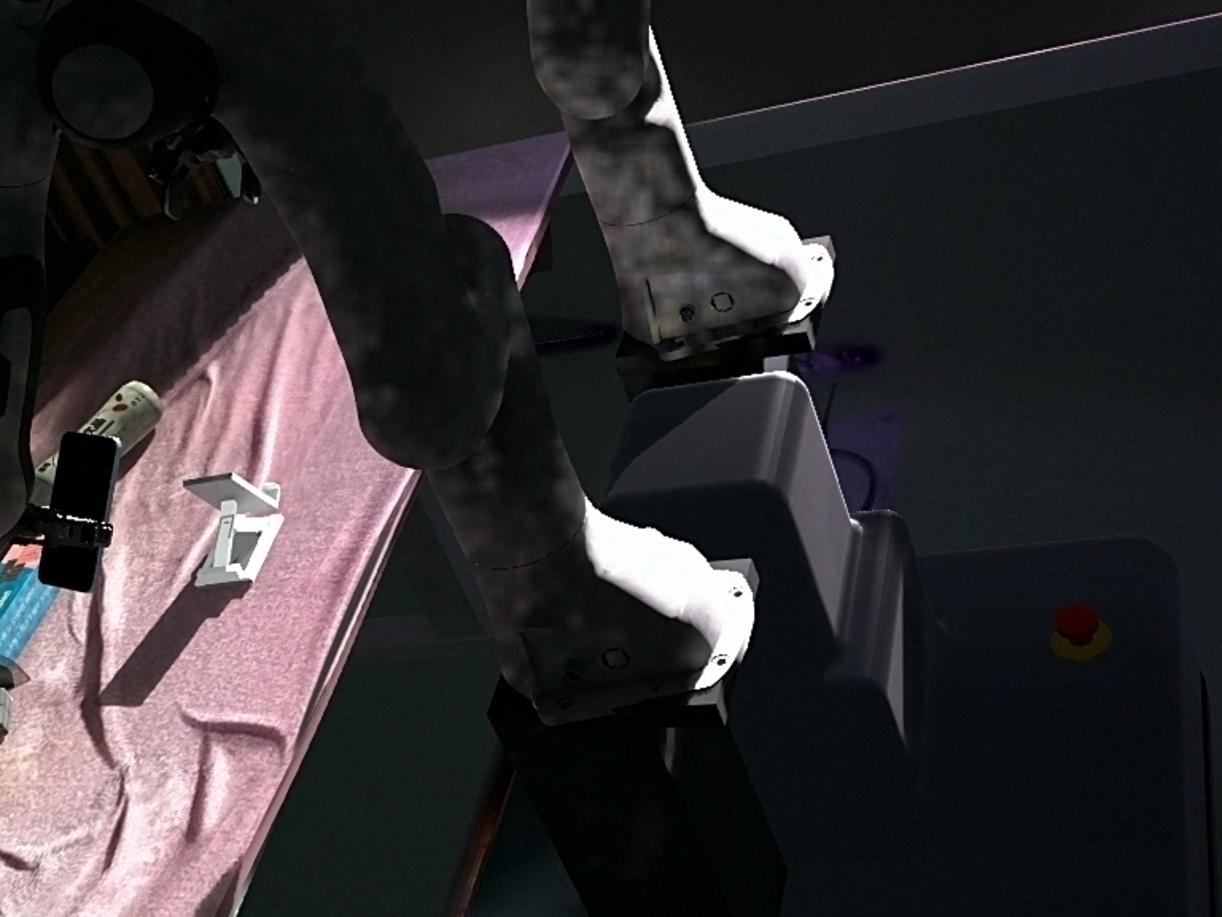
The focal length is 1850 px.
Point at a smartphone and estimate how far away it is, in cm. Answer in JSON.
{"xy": [94, 483], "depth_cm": 172.8}
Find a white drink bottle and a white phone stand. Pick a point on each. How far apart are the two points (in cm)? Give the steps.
White drink bottle: at (124, 422), depth ≈ 217.6 cm
White phone stand: at (247, 543), depth ≈ 194.2 cm
Gap across the image ≈ 21.0 cm
Depth gap = 217.6 − 194.2 = 23.4 cm
Straight-line distance = √(gap across the image² + depth gap²) = √(21.0² + 23.4²) = 31.4 cm
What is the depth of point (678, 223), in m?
1.841
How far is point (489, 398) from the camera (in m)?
1.337
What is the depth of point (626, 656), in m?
1.509
